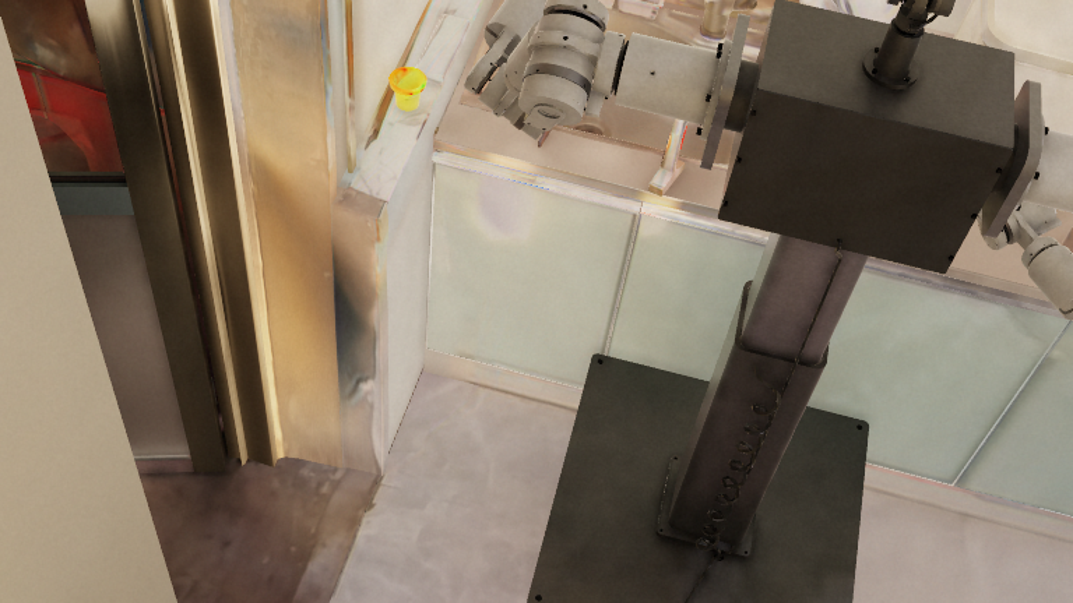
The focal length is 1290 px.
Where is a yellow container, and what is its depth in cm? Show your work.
Location: (410, 80)
Edge pixels: (404, 67), (416, 107)
Size in the image = √((416 - 404)² + (107 - 67)²) = 42 px
Physical size ≈ 7.0 cm
Distance from the camera = focal length · physical size / size in the image = 1290 · 7.0 / 42 = 215.0 cm
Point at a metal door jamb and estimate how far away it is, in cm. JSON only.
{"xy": [199, 101], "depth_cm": 188.6}
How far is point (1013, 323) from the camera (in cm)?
227.6
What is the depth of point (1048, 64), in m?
2.06
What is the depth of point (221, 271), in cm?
220.6
